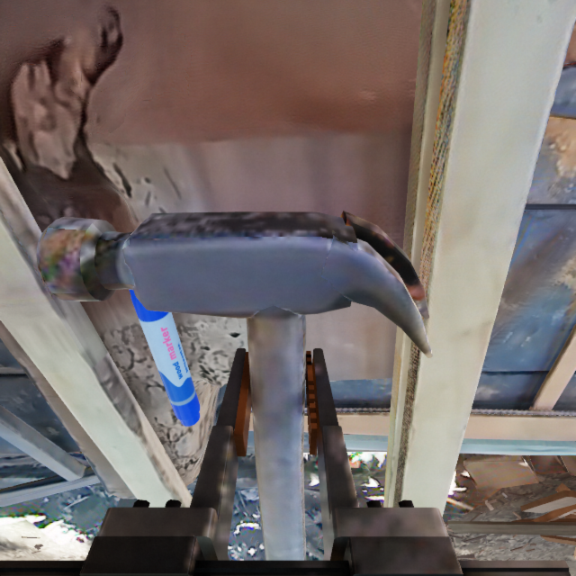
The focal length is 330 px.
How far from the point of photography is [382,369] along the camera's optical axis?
0.240 meters

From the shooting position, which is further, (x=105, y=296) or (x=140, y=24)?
(x=140, y=24)

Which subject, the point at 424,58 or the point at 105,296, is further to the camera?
the point at 424,58

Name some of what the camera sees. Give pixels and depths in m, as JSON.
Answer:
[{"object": "pale blue bar", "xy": [526, 448], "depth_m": 0.514}, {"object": "grey bar", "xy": [30, 443], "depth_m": 0.500}, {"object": "pale wooden slat", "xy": [434, 21], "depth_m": 0.120}, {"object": "blue marker", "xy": [166, 366], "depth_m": 0.216}]

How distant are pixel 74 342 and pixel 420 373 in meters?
0.211

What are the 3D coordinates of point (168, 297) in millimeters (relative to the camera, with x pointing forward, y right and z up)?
(102, -36, -3)

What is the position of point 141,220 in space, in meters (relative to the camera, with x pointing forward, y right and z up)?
(0.183, -0.081, 0.037)

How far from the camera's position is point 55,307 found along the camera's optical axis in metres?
0.193

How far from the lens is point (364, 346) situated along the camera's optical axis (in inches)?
9.01

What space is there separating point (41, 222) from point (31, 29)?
101 mm

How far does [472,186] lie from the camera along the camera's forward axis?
0.135 metres

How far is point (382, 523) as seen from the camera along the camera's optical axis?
0.257 ft

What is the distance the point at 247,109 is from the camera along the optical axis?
160mm

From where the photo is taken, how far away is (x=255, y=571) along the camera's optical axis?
75mm

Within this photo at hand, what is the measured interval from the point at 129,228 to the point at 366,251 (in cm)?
16.0

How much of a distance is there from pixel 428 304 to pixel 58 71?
0.727 feet

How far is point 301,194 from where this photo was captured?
0.173m
